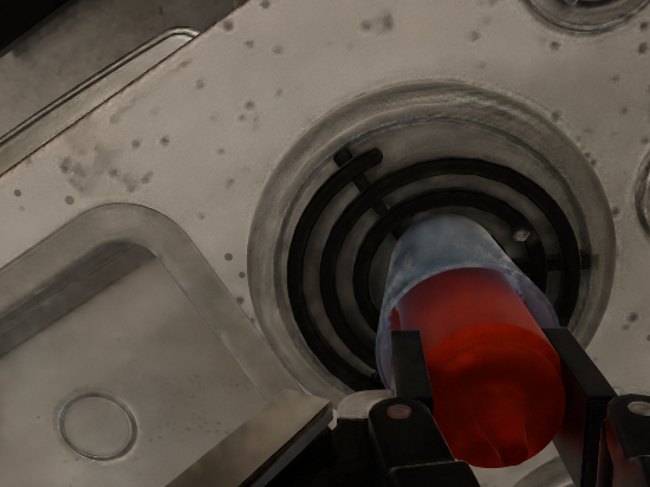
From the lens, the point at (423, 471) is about 3.8 inches away.
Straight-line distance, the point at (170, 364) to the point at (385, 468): 10.2 inches.
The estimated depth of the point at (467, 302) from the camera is 6.2 inches.
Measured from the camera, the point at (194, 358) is 13.7 inches away.
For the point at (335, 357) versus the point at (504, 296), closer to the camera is the point at (504, 296).
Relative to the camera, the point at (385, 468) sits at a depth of 4.1 inches.
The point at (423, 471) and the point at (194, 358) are 10.4 inches apart.
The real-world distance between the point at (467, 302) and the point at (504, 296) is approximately 0.4 inches.
